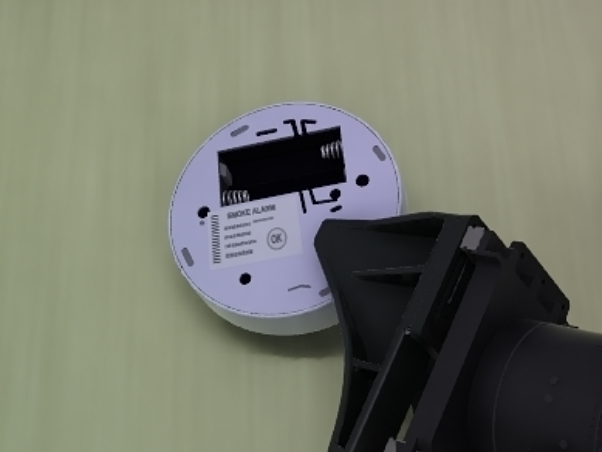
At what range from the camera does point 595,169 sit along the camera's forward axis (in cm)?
54.0

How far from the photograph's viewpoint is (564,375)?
356 mm

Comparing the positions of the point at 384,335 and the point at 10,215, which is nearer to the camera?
the point at 384,335

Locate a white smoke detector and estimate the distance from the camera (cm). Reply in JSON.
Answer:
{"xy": [341, 166], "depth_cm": 49.4}

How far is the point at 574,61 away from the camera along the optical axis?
22.39 inches

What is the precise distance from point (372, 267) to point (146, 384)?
12.9cm

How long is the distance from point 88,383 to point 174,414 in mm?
41

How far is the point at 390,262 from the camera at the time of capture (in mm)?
427

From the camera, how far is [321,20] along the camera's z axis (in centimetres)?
58.4

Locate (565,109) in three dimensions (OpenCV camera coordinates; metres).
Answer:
(0.132, -0.058, 0.556)

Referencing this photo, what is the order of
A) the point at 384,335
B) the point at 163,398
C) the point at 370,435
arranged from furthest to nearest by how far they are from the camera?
the point at 163,398 → the point at 384,335 → the point at 370,435

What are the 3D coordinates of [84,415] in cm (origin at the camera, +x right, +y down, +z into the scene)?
(-9.5, 8.3, 49.2)

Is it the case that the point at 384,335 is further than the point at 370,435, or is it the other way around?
the point at 384,335

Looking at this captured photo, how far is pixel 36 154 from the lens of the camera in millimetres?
552

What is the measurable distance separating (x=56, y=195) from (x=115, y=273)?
0.052 m

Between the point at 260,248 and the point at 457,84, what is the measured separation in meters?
0.158

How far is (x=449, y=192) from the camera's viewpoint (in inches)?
21.13

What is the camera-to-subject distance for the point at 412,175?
0.541m
